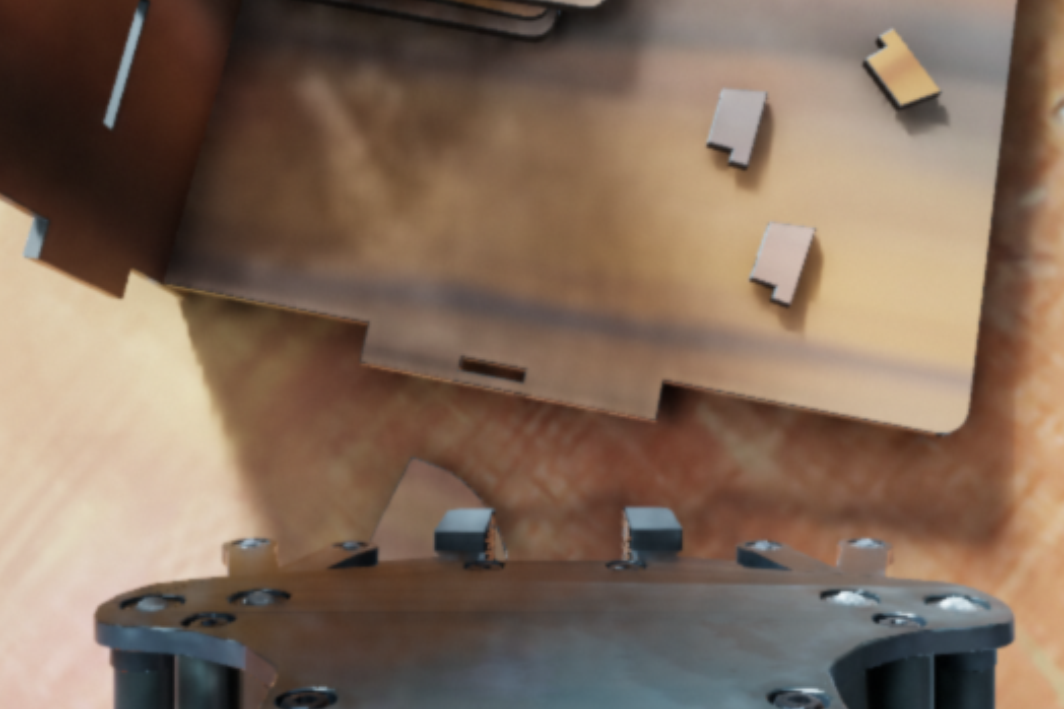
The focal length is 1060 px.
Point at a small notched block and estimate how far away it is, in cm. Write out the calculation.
Location: (744, 108)
Edges: (727, 154), (745, 89)
Span in the image = sqrt((745 - 727)^2 + (154 - 89)^2) = 67 px
Real span ≈ 1.4 cm
Distance from the camera = focal length * real span / span in the image = 1060 * 1.4 / 67 = 22.1 cm
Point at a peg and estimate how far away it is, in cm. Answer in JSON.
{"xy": [780, 244], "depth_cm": 21.9}
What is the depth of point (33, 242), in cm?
17.3
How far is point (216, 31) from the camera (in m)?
0.223
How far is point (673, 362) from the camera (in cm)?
21.7
